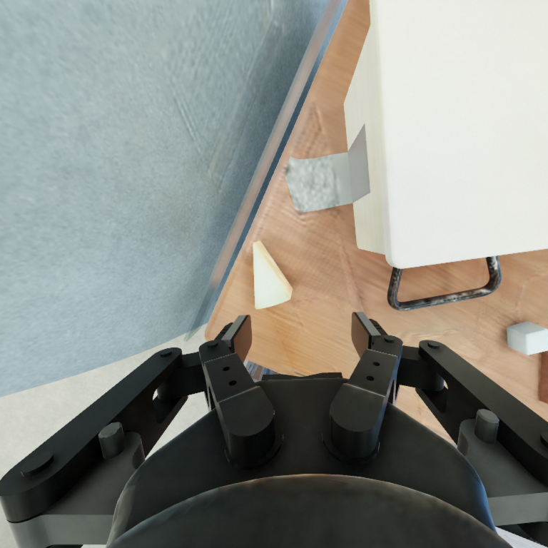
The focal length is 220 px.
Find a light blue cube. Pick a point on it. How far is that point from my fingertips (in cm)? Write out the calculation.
Where the fingertips would meet: at (301, 328), depth ≈ 15.3 cm
Light blue cube: at (526, 335), depth ≈ 22.6 cm
Forward = object depth - fingertip depth = 22.6 - 15.3 = 7.3 cm
Right of the fingertips ≈ 22.9 cm
Down from the fingertips ≈ 2.7 cm
Straight-line distance = sqrt(forward^2 + right^2 + down^2) = sqrt(7.3^2 + 22.9^2 + 2.7^2) = 24.2 cm
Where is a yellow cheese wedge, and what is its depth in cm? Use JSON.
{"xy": [265, 287], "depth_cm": 19.7}
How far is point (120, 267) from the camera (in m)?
0.20
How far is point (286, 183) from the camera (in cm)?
21.4
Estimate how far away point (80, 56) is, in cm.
12.6
